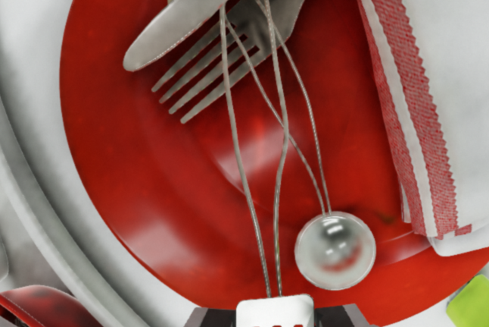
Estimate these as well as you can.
In the end effector's frame, what displacement reaches the small metal ladle?
33 millimeters right / 20 millimeters up / 27 millimeters forward.
